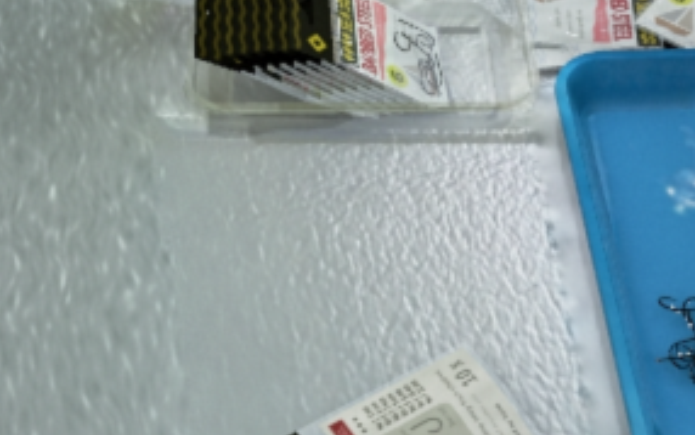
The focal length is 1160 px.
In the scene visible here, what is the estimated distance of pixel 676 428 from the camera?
0.518m

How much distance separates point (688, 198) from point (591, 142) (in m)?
0.060

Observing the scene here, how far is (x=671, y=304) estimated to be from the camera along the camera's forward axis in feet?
1.833

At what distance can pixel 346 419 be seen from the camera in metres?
0.520

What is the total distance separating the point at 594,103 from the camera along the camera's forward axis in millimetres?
637

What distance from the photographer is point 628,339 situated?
0.526 m

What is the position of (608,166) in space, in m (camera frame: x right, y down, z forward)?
(0.139, -0.027, 0.613)

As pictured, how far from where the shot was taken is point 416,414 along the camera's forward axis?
51.8cm

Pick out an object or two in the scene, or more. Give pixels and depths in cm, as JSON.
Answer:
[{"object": "clear plastic box", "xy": [506, 44], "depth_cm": 65.4}]

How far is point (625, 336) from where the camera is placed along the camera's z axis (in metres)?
0.519

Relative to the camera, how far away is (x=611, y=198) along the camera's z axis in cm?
59.9

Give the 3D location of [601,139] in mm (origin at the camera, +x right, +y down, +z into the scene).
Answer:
(138, -42, 624)
